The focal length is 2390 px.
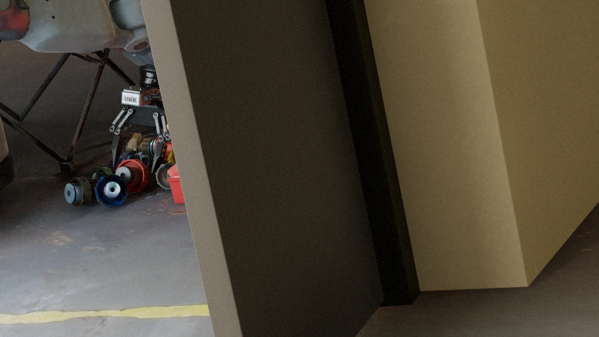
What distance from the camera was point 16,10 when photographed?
3901 millimetres

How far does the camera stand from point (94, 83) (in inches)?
181.13

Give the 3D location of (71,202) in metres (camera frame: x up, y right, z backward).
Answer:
(-0.062, -0.412, -4.314)

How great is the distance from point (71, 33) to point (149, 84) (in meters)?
0.403

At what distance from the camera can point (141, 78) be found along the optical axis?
14.332 feet

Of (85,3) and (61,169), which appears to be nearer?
(85,3)

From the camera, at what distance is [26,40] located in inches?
155.89

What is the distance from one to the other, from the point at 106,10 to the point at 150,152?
0.524 metres

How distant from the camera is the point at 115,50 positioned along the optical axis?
4.145 meters

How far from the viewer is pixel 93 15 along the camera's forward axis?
4.020 m

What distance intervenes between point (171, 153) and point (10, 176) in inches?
12.12

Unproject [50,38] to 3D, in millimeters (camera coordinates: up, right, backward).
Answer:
(215, -413, -3958)

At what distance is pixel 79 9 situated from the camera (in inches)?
157.67

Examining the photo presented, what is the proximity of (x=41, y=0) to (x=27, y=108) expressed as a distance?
1068mm

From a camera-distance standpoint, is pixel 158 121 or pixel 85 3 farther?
pixel 158 121

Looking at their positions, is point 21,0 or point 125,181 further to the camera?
point 125,181

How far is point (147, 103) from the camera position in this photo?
432.9 cm
